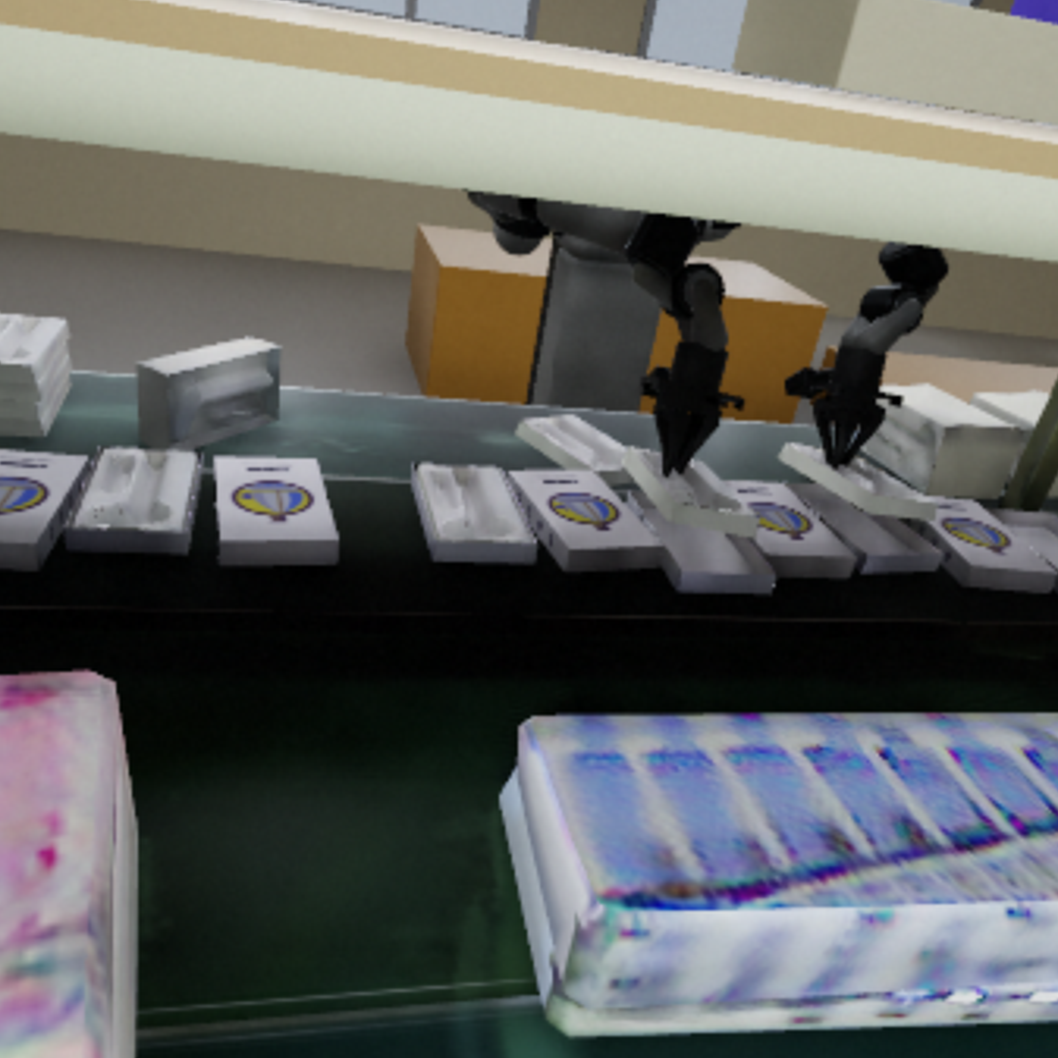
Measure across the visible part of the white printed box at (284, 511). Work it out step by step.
Real span ≈ 11.0 cm
Endpoints: (217, 511), (331, 511)
Apparent span = 331 − 217 = 114 px
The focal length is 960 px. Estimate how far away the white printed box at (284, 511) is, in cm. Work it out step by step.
Depth = focal length × real span / apparent span = 960 × 11.0 / 114 = 92.6 cm
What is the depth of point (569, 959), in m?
0.521
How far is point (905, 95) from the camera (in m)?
0.799
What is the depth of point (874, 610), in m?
1.016
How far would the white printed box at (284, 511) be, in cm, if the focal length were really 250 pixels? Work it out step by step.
Depth = focal length × real span / apparent span = 250 × 11.0 / 114 = 24.1 cm
